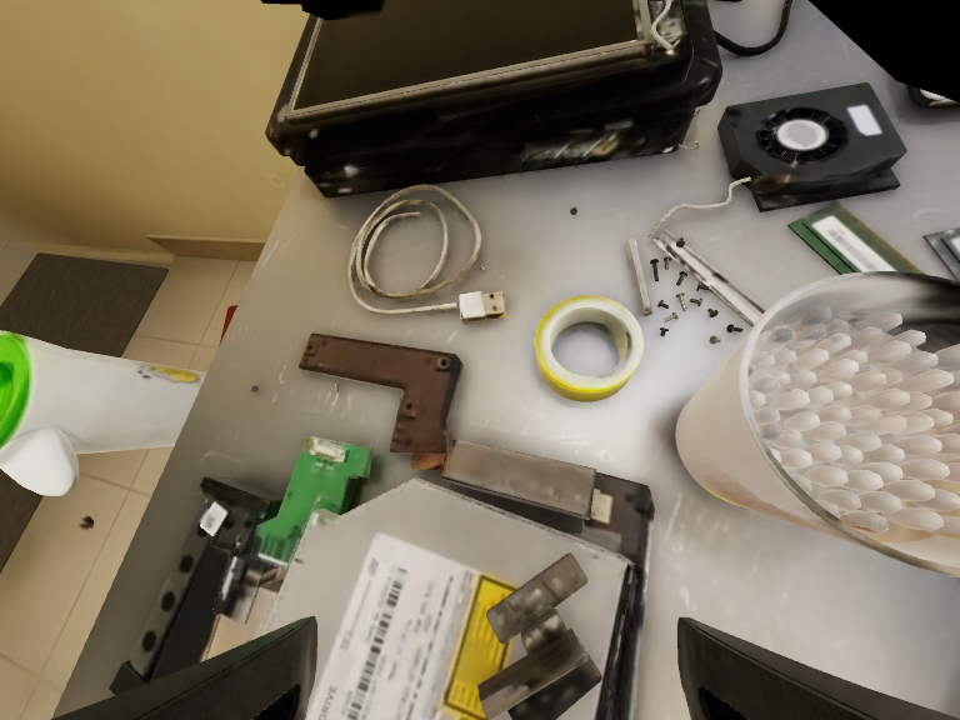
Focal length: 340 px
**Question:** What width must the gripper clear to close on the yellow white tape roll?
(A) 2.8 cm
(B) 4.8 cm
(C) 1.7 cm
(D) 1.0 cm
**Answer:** B

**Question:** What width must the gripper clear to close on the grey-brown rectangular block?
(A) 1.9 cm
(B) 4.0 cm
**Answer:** A

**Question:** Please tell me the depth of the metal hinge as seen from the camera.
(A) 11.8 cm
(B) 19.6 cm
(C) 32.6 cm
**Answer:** A

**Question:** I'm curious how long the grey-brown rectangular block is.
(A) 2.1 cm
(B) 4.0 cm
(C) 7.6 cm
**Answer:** C

